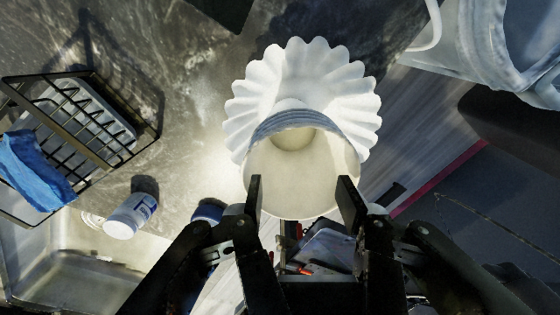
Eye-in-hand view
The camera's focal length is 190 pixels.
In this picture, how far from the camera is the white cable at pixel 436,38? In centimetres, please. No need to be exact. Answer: Roughly 23 cm.
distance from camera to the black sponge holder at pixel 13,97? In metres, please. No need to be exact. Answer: Looks like 0.16 m.
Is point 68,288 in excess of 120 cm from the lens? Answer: No
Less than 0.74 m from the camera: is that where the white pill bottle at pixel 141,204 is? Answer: Yes
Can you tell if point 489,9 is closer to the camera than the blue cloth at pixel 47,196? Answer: No
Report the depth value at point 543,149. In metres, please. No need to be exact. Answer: Its depth is about 0.73 m.
